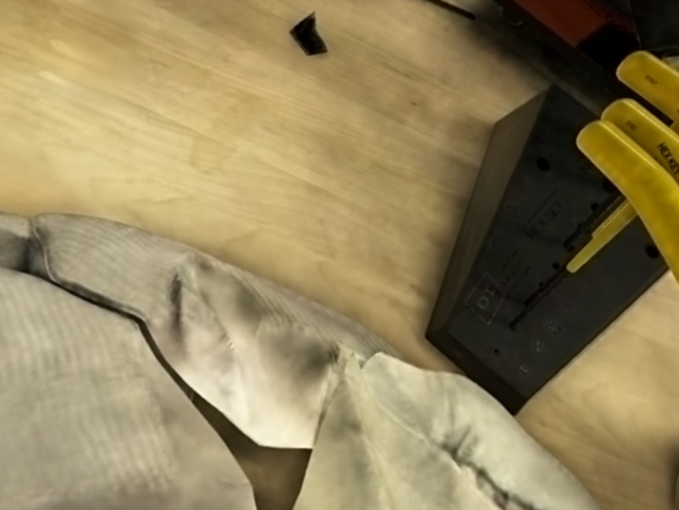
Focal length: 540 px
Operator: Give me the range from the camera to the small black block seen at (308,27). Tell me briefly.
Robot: 36.2 centimeters from the camera.
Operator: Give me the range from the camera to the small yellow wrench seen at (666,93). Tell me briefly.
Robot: 23.5 centimeters from the camera.
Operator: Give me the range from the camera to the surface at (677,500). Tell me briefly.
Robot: 26.9 centimeters from the camera.
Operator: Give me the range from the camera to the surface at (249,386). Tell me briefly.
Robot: 19.1 centimeters from the camera.
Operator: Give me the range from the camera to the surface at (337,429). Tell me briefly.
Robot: 19.7 centimeters from the camera.
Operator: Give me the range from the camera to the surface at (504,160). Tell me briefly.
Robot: 33.6 centimeters from the camera.
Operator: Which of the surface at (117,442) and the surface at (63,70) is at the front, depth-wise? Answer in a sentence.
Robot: That would be the surface at (117,442).
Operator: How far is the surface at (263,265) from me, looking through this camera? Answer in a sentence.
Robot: It's 25.6 centimeters away.
